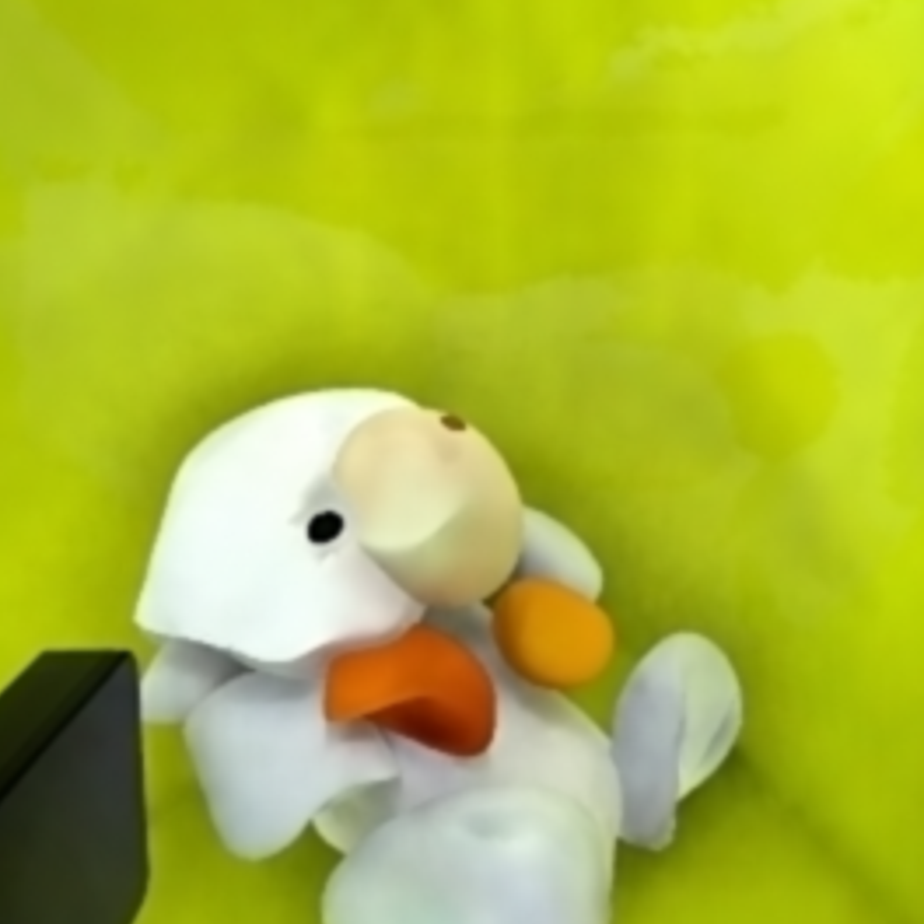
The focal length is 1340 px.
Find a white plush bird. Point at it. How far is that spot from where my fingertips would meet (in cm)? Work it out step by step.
Where the fingertips would meet: pixel (555, 726), depth ~ 11.2 cm
White plush bird: pixel (278, 596), depth ~ 10.9 cm
Forward = object depth - fingertip depth = 10.9 - 11.2 = -0.3 cm
Right of the fingertips ~ -2.3 cm
Down from the fingertips ~ -1.2 cm
Total distance = sqrt(forward**2 + right**2 + down**2) = sqrt((-0.3)**2 + (-2.3)**2 + (-1.2)**2) = 2.6 cm
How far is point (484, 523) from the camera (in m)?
0.11
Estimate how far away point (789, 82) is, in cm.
11.3
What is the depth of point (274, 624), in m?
0.11
